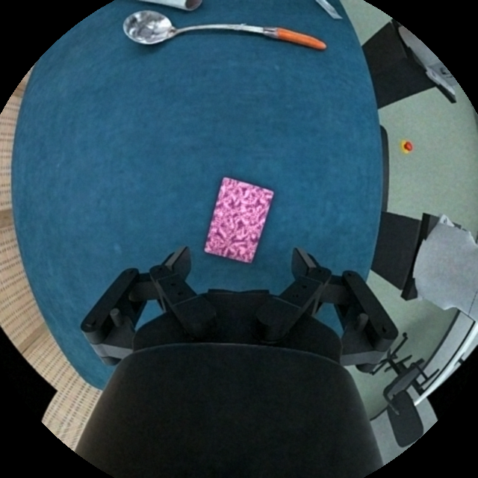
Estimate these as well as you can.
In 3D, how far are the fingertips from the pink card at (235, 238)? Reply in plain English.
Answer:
The pink card at (235, 238) lies roughly 55 mm from the fingertips.
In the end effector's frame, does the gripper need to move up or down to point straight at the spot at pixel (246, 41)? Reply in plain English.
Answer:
In the gripper frame, the vertical direction toward the spot at pixel (246, 41) is up.
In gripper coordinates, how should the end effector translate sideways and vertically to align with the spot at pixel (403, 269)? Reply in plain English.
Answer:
The alignment correction needed for the spot at pixel (403, 269) in the gripper frame is 314 mm to the right and 76 mm down.
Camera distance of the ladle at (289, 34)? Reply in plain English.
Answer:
Seen from the camera, the ladle at (289, 34) lies at a depth of 131 mm.
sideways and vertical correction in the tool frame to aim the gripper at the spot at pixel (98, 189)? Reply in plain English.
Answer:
To center the spot at pixel (98, 189) on the tool axis, the gripper moves 190 mm to the left and 64 mm up.
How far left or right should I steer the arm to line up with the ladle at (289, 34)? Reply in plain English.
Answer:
I need to move sideways to line up with the ladle at (289, 34), and the move is 63 mm to the right.
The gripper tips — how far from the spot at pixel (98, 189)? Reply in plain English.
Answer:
The distance from the fingertips to the spot at pixel (98, 189) is 207 mm.
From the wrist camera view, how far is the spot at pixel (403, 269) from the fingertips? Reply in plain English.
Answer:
The spot at pixel (403, 269) lies roughly 335 mm from the fingertips.
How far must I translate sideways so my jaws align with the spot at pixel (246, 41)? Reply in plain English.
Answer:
The lateral shift required before the jaws line up with the spot at pixel (246, 41) is 5 mm to the right.
